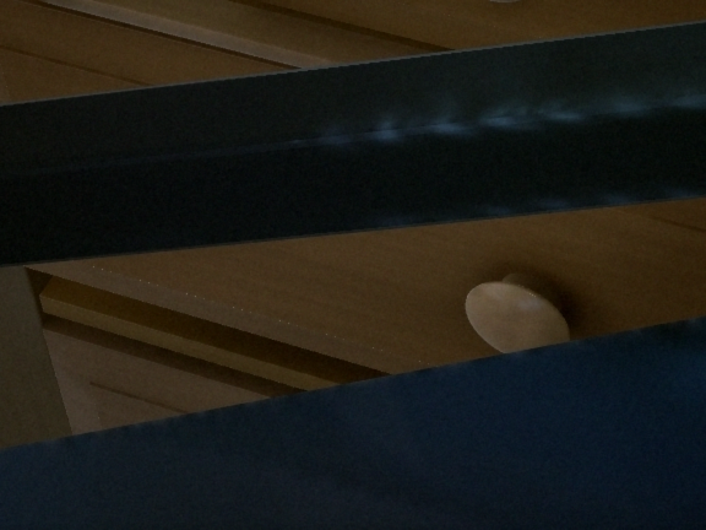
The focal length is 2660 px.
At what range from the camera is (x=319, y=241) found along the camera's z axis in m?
1.134

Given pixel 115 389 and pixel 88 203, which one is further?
pixel 115 389

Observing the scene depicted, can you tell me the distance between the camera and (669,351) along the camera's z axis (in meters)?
0.454

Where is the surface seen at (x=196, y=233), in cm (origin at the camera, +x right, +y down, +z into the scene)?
(-2.8, -0.6, 47.5)

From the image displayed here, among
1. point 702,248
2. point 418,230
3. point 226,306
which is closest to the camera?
point 702,248

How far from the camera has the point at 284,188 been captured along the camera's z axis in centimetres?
46.3

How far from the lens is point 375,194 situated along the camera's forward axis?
46.1 cm

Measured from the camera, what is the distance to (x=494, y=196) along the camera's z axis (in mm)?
457

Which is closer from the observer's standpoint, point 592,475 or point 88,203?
point 592,475

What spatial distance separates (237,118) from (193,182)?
0.014 metres

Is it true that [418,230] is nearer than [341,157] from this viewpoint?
No

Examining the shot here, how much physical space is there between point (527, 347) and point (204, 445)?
0.645m

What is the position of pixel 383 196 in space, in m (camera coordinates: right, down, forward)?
(0.005, -0.012, 0.461)

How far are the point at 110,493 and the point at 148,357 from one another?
83.4cm

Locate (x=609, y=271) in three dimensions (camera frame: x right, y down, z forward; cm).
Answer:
(10.3, 0.3, 106.5)

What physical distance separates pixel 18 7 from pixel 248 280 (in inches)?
6.33

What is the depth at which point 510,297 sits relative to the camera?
1.074 metres

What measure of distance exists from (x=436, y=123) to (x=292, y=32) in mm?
603

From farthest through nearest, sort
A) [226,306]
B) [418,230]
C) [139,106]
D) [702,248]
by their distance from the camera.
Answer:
[226,306]
[418,230]
[702,248]
[139,106]

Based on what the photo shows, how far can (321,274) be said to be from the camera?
115.1cm

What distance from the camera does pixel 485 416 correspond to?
449 millimetres

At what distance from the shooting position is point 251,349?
4.089 ft

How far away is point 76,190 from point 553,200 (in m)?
0.084
